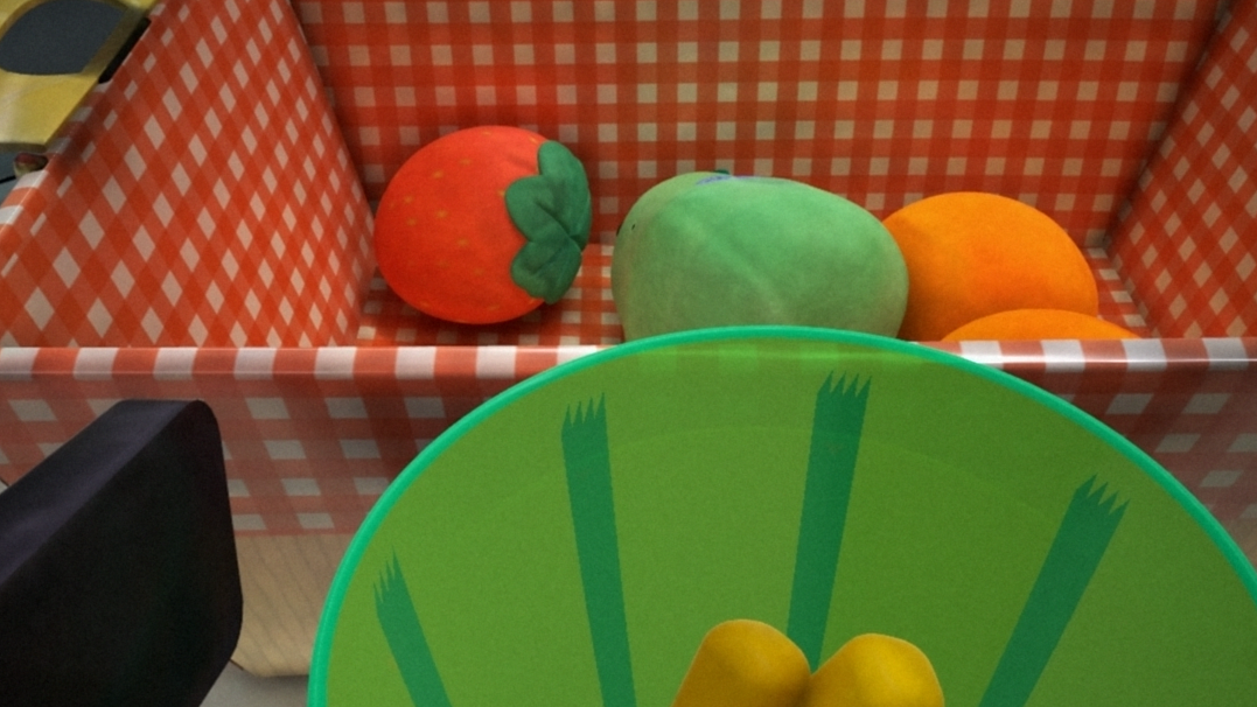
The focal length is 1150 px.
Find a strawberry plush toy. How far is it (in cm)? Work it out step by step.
Pixel: (481, 211)
Edges: (373, 225), (590, 225)
Size in the image = 590 - 373 = 217 px
True size ≈ 5.4 cm
Distance from the camera = focal length * true size / size in the image = 1150 * 5.4 / 217 = 28.6 cm
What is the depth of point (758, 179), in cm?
24.3
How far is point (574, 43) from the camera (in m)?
0.30
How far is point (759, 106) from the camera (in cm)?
30.6
